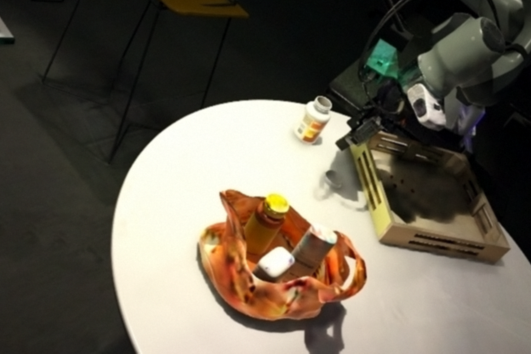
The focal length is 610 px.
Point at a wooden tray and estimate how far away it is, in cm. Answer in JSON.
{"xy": [410, 217], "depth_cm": 125.6}
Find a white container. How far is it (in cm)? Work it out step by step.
Pixel: (316, 114)
Endpoints: (300, 141), (326, 97)
Apparent span = sqrt((326 - 300)**2 + (141 - 97)**2) = 51 px
Actual span ~ 10.4 cm
Distance from the camera = focal length * actual span / apparent span = 610 * 10.4 / 51 = 124.4 cm
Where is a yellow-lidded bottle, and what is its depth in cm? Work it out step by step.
Pixel: (258, 237)
Endpoints: (247, 222), (273, 238)
Apparent span = sqrt((273 - 247)**2 + (238 - 222)**2) = 31 px
Actual span ~ 4.8 cm
Distance from the camera = focal length * actual span / apparent span = 610 * 4.8 / 31 = 94.5 cm
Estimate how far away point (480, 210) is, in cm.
135.1
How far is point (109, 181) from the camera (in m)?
2.37
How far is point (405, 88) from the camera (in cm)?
107.1
